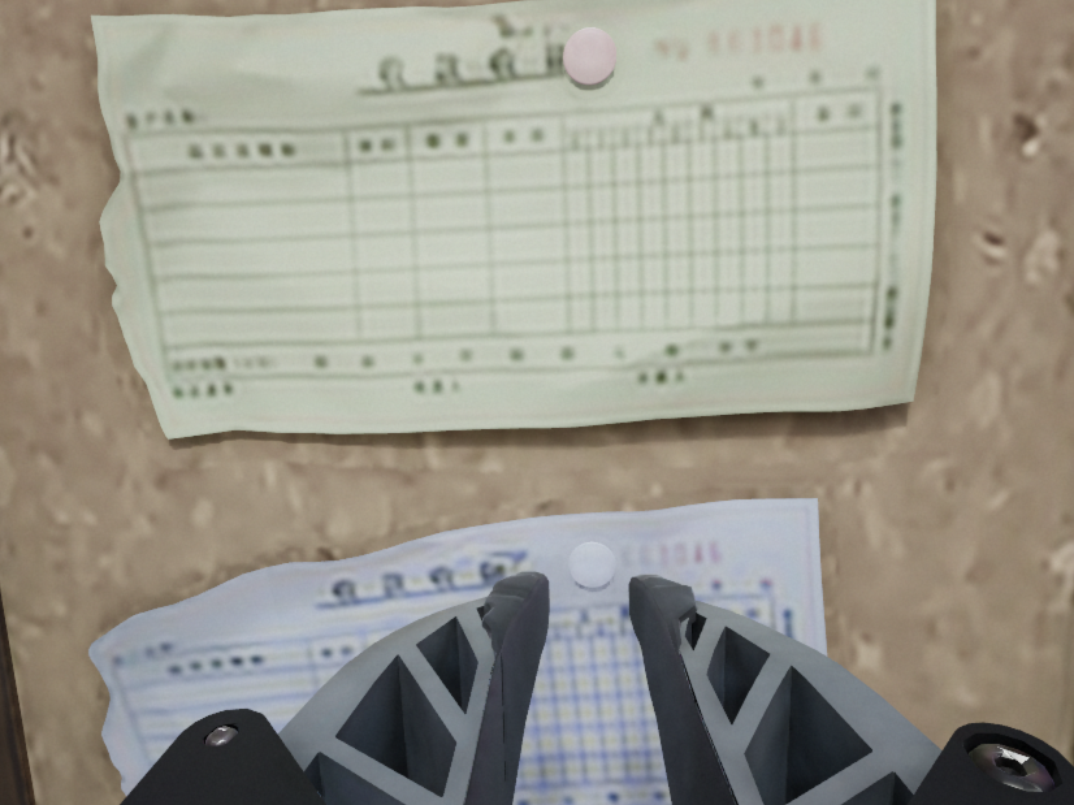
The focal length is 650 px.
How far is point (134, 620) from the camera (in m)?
0.147
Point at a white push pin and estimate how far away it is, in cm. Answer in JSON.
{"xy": [592, 559], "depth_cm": 14.4}
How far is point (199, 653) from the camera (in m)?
0.150
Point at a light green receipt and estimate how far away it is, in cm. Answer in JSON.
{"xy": [646, 286], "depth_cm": 13.4}
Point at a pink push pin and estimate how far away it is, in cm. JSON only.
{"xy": [588, 46], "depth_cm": 12.8}
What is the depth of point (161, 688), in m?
0.152
